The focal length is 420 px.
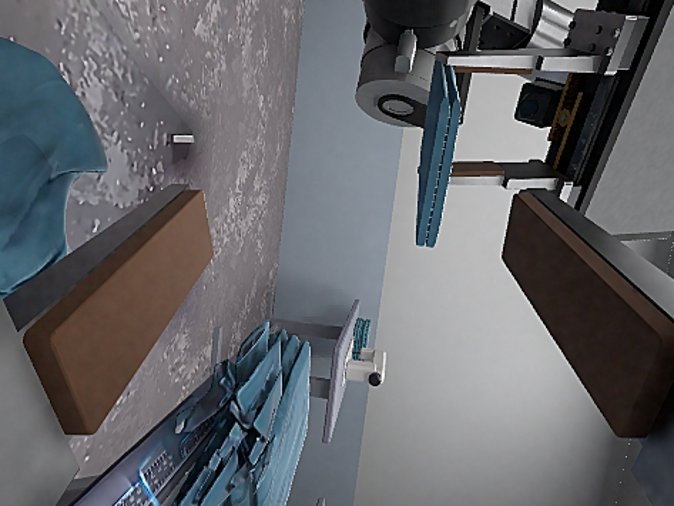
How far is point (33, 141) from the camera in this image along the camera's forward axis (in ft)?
0.77

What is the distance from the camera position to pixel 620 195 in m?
0.24

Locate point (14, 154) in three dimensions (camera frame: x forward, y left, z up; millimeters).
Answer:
(219, 160, 49)

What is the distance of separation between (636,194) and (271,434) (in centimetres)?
43.8

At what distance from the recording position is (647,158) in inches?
8.98

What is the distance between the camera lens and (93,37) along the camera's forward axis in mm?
1241

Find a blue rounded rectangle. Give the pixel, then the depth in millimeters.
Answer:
[436,136], 138 millimeters

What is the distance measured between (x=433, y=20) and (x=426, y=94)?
74 millimetres

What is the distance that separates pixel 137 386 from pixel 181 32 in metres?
1.41

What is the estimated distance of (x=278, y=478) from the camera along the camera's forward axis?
546 mm

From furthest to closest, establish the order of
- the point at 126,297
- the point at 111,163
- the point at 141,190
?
1. the point at 141,190
2. the point at 111,163
3. the point at 126,297

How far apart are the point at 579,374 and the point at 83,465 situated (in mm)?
1790

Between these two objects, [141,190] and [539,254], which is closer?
[539,254]

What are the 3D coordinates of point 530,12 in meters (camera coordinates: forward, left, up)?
(0.474, -0.227, 0.281)

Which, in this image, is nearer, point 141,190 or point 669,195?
point 669,195

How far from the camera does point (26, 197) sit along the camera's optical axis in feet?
0.73

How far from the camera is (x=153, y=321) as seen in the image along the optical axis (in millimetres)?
64

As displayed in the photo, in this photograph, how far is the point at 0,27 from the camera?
3.201 feet
